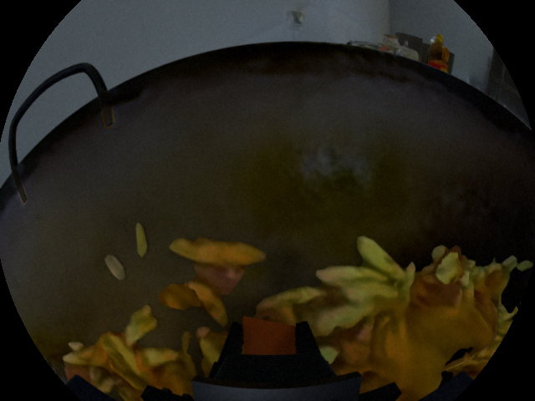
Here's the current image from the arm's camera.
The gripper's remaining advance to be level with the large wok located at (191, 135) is 1.9 cm.
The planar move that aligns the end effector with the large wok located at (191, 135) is 5.1 cm to the left and 12.3 cm up.
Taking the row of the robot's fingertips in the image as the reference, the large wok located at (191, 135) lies above it.
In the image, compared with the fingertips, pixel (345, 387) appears lower.
